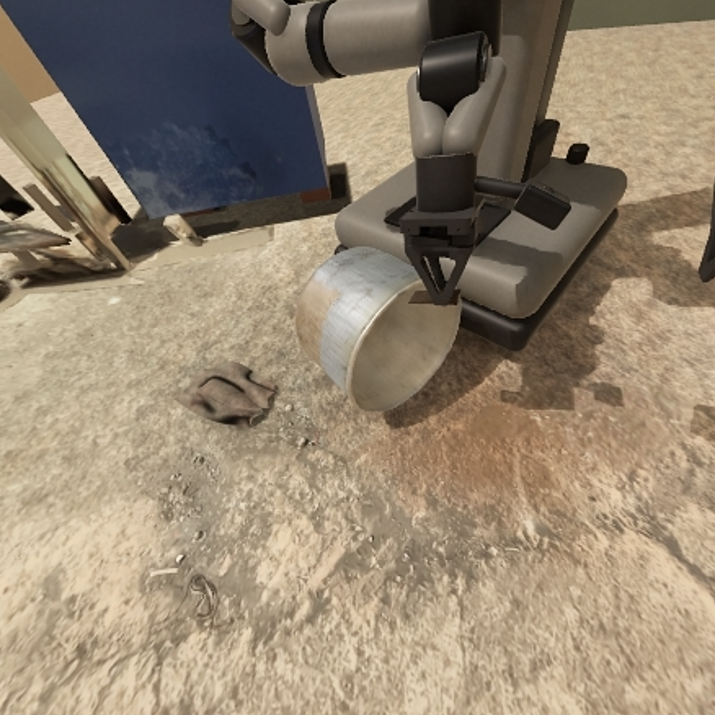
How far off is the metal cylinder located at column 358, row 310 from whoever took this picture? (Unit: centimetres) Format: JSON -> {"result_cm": 45.3}
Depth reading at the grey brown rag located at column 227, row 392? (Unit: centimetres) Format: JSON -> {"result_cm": 66.3}
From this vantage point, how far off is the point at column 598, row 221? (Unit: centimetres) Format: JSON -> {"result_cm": 59.2}
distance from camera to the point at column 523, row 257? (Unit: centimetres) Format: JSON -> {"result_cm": 52.7}
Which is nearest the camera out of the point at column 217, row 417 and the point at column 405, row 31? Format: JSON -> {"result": "point at column 405, row 31"}
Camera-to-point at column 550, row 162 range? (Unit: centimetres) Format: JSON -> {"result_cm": 70.1}
